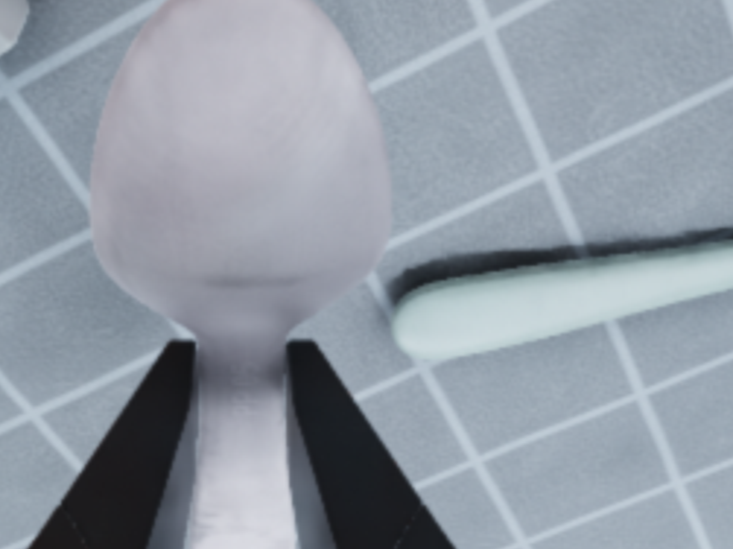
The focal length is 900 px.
How far back from the lens is the green spoon at (530, 305)? Tell me briefly.
The range from the camera to the green spoon at (530, 305) is 226mm.
How far back from the lens is the pink spoon at (281, 173)? Tell me briefly.
The range from the camera to the pink spoon at (281, 173) is 87mm.
How far back from the lens is point (457, 471)? Tell me briefly.
The range from the camera to point (457, 471) is 265mm.
How far back from the lens is point (600, 343)? Tell me briefly.
The range from the camera to point (600, 343) is 247mm.
How far back from the lens is point (162, 480)? Tell me briefly.
The range from the camera to point (162, 480) is 100mm.
How far back from the lens is point (328, 261)? Tell me briefly.
The range from the camera to point (328, 261) is 97mm.
